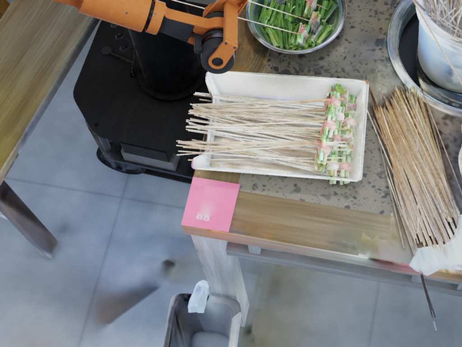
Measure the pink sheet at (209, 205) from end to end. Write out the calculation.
True span ≈ 10.9 cm
Edge pixels: (204, 228), (216, 180)
Span in pixels = √((216 − 204)² + (228 − 180)²) = 49 px
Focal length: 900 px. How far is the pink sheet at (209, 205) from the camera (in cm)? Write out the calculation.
Distance from the camera = focal length × true span ÷ span in pixels = 900 × 10.9 ÷ 49 = 200.2 cm
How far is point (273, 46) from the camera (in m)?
1.99
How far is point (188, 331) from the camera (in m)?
2.43
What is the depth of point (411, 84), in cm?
197.3
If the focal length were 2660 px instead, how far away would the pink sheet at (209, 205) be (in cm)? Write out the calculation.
Distance from the camera = focal length × true span ÷ span in pixels = 2660 × 10.9 ÷ 49 = 591.7 cm
